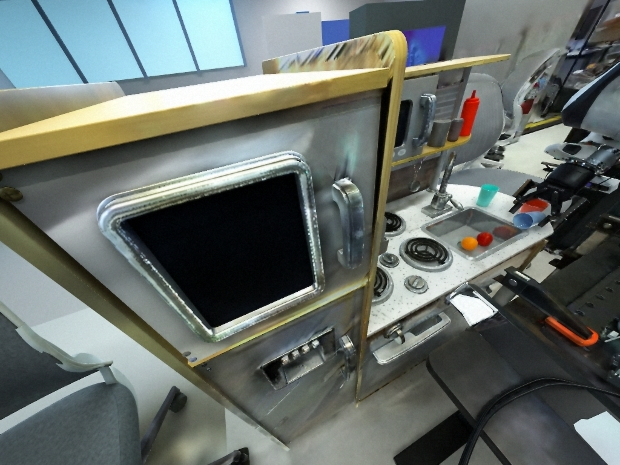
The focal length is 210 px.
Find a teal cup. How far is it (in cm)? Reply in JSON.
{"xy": [484, 195], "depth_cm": 70.2}
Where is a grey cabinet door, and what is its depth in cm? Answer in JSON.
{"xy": [299, 378], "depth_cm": 41.7}
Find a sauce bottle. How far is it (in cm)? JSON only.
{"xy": [466, 114], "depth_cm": 55.9}
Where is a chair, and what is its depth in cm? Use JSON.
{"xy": [516, 82], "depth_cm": 160.9}
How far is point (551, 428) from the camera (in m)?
0.21
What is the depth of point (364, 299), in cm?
34.5
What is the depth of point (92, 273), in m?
0.15
